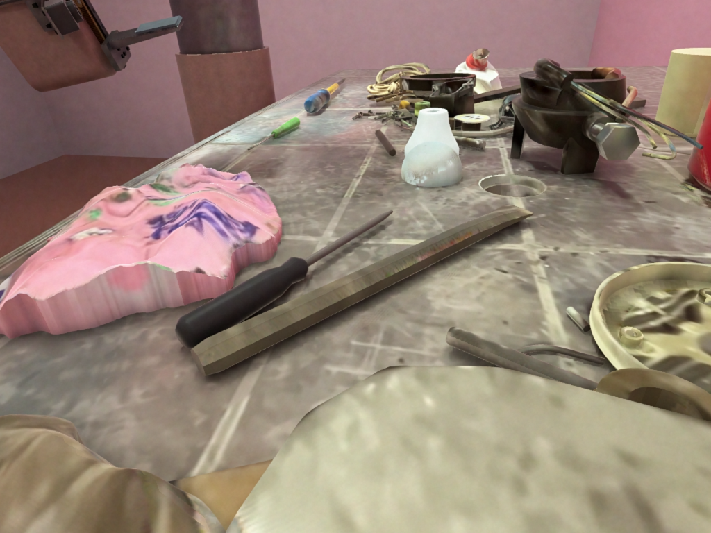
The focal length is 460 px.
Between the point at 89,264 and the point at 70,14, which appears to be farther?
the point at 70,14

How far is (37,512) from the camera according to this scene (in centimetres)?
13.3

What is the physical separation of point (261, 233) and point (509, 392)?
0.207m

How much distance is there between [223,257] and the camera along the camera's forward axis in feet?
0.924

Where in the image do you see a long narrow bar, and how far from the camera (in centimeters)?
(209,359), 20.6 centimeters

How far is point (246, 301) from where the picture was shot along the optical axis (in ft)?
0.797

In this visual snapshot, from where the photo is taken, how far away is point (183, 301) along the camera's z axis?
0.264 metres

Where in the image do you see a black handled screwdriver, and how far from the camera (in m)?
(262, 291), 0.251 m

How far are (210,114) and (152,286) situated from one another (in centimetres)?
68.7

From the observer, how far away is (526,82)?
0.427 meters

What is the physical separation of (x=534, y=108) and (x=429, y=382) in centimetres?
35.6

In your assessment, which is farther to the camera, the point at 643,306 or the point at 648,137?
the point at 648,137

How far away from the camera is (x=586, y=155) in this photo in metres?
0.419

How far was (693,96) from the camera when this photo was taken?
19.39 inches

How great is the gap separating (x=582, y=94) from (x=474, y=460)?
1.195 ft

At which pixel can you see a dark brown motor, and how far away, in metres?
(584, 106), 0.399 metres

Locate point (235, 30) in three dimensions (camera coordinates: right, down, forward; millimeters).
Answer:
(-211, -417, 804)

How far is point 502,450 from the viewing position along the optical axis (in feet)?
0.422

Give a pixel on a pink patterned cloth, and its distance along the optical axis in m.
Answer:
(203,222), 0.291 m

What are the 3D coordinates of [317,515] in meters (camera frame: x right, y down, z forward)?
(-0.010, 0.066, 0.120)
